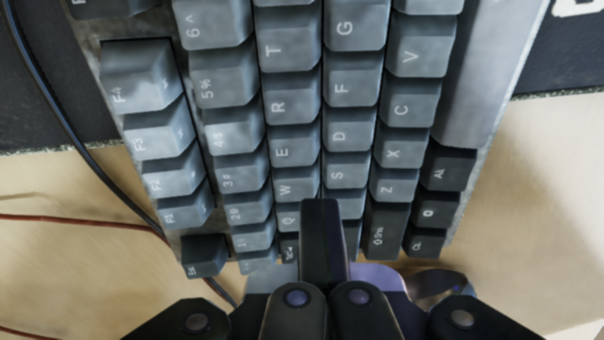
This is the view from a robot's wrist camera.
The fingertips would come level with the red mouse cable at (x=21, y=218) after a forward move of 6.8 centimeters.
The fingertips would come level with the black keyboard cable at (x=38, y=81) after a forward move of 4.3 centimeters.
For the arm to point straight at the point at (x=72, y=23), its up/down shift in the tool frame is 5.7 centimeters up.
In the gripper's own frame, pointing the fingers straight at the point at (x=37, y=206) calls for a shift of 14.2 centimeters to the left and 4.4 centimeters down.
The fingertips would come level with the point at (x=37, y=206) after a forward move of 8.1 centimeters.
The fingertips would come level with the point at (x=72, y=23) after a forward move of 1.2 centimeters.
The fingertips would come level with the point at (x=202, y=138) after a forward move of 2.9 centimeters.
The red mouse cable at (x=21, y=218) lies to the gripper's left.
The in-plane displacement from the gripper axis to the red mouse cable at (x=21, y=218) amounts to 14.3 centimeters to the left and 4.2 centimeters down.
